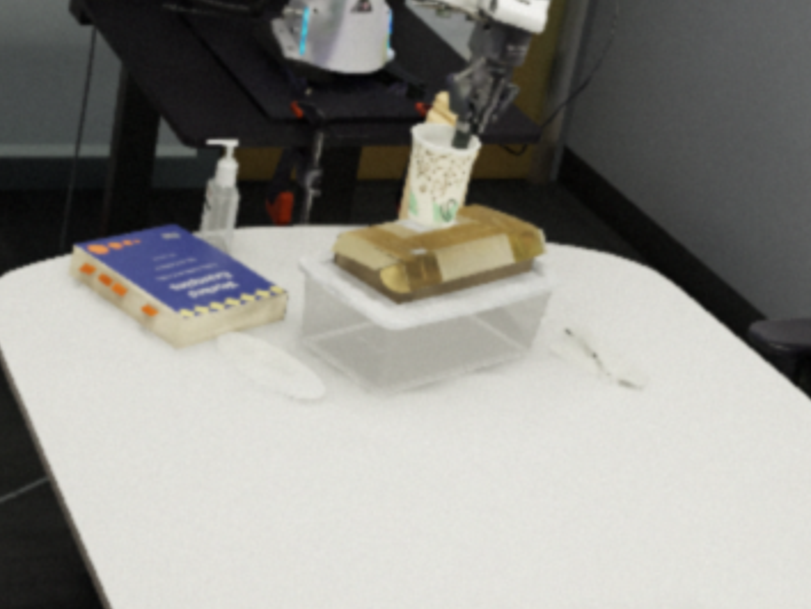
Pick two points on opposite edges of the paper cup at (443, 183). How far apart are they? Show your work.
Actual size ≈ 13.3 cm
Opposite edges: (441, 228), (447, 126)
Size in pixels = √((447 − 441)² + (228 − 126)²) = 102 px
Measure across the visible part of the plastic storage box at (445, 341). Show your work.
Actual size ≈ 32.5 cm
Opposite edges: (302, 332), (531, 347)
Size in pixels = √((531 − 302)² + (347 − 332)²) = 229 px
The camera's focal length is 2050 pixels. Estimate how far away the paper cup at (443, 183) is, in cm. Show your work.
Depth = focal length × actual size / size in pixels = 2050 × 13.3 / 102 = 267.3 cm
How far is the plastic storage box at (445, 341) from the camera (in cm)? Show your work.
Depth = focal length × actual size / size in pixels = 2050 × 32.5 / 229 = 290.9 cm
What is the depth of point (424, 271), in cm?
265.5
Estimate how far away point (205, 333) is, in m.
2.693
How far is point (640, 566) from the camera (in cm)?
241.2
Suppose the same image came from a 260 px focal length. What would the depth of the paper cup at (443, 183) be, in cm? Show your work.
Depth = focal length × actual size / size in pixels = 260 × 13.3 / 102 = 33.9 cm
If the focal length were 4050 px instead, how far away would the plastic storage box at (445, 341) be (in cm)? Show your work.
Depth = focal length × actual size / size in pixels = 4050 × 32.5 / 229 = 574.8 cm
